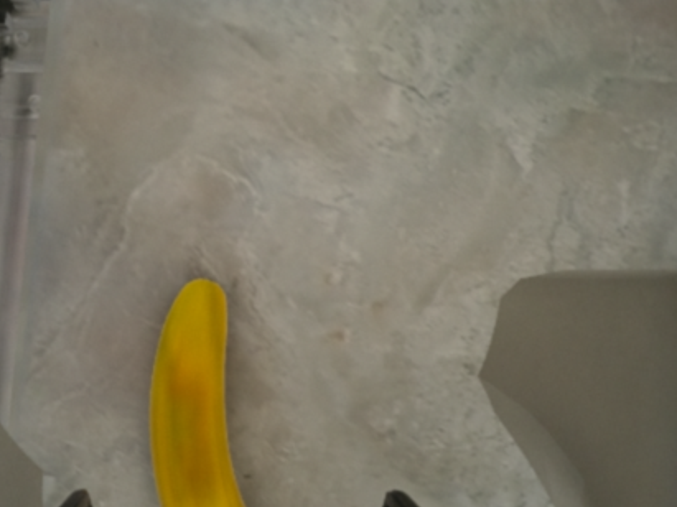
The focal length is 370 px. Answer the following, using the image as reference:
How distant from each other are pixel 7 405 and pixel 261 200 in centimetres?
16.5

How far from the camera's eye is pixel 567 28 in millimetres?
264

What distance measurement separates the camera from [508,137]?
236 mm

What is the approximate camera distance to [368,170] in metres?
0.210

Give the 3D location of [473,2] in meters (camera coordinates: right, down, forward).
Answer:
(0.064, -0.137, 0.254)

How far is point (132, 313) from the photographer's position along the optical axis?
155mm

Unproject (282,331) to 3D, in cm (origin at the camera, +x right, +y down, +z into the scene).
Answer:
(-3.0, 3.8, 17.5)

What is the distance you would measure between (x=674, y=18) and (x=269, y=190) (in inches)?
9.64

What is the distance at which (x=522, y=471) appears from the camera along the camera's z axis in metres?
0.191

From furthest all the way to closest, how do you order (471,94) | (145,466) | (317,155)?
(471,94) > (317,155) > (145,466)

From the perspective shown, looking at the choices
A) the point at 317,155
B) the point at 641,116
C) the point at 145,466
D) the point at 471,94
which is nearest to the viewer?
the point at 145,466

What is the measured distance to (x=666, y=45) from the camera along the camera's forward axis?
0.910 feet

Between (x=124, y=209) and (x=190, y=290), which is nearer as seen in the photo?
(x=190, y=290)

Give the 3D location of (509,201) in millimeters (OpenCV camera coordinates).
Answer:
(77, -24, 227)

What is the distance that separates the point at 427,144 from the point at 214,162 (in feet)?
0.366

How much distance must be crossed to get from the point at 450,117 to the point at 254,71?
0.107m

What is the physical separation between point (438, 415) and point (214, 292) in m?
0.120

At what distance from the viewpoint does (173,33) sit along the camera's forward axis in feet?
0.652

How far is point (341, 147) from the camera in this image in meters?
0.209

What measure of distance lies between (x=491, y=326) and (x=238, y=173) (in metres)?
0.146

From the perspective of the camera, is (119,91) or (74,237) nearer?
(74,237)

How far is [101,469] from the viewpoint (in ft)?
0.437

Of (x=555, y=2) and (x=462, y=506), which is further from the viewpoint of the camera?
(x=555, y=2)
